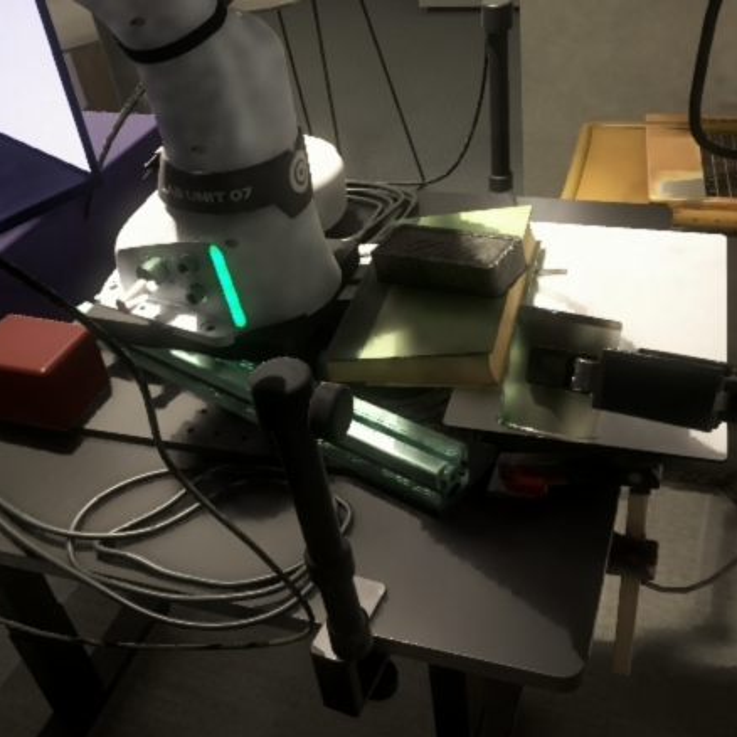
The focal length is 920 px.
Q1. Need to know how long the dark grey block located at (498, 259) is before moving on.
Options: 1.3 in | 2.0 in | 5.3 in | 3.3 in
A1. 5.3 in

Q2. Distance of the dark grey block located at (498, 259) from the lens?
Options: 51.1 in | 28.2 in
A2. 28.2 in

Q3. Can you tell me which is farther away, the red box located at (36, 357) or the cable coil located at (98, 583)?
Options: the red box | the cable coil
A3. the red box

